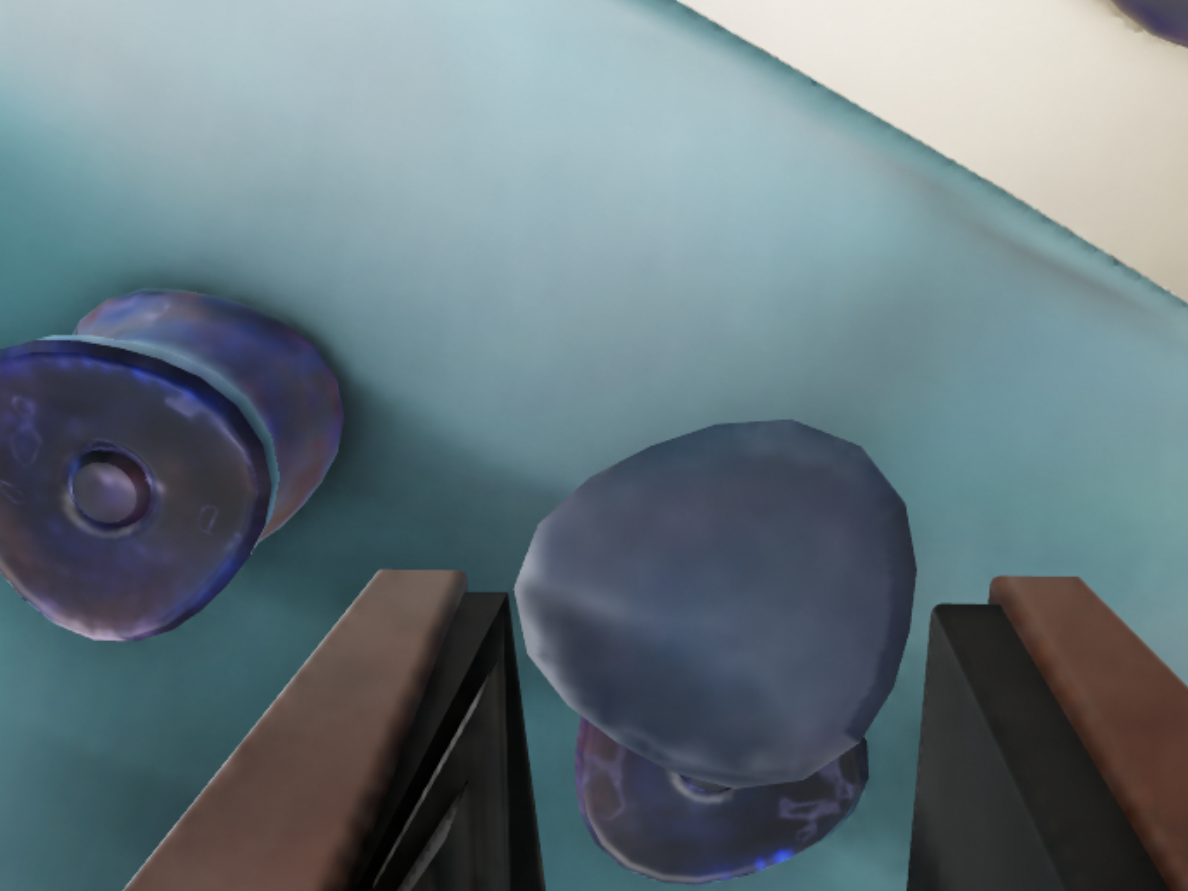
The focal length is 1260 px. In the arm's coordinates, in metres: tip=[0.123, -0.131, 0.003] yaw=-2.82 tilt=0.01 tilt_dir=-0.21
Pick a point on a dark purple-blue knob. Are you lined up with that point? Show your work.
Dark purple-blue knob: pixel (106, 448)
Where the gripper would land: (706, 494)
Offset right in the picture ≈ -0.043 m
Offset up in the picture ≈ 0.009 m
Picture right, in the arm's axes = (cos(yaw), sin(yaw)) = (cos(-2.82), sin(-2.82)) = (-0.949, -0.316)
Picture up, in the arm's axes = (-sin(yaw), cos(yaw)) = (0.316, -0.949)
Move = offset right × picture right + offset up × picture up = -0.043 × (-0.949, -0.316) + 0.009 × (0.316, -0.949) = (0.044, 0.005) m
Goal = tip + move = (0.123, -0.131) + (0.044, 0.005) = (0.167, -0.126) m
Distance to move = √(0.044² + 0.005²) = 0.044 m
Lined up (within 0.02 m)? 0.044 ≥ 0.02, so no
